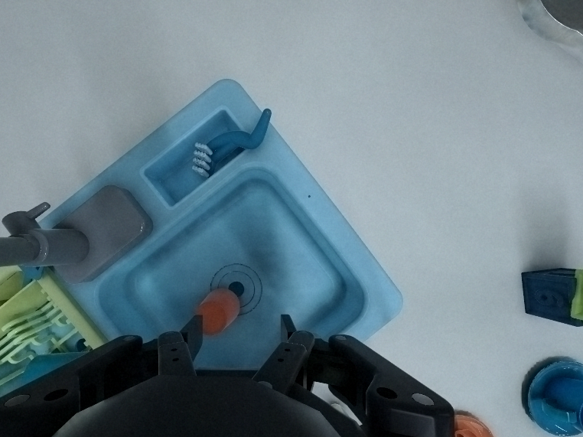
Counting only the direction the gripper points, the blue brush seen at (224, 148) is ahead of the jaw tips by 37 millimeters.
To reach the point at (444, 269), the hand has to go right.
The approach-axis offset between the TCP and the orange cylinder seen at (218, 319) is 45 millimeters.
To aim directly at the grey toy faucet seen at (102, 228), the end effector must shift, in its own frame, up.
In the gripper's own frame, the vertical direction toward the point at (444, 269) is up.
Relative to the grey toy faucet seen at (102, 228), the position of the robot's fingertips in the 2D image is lower.
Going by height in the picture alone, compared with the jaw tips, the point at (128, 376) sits lower.
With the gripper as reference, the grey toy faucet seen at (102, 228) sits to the left.
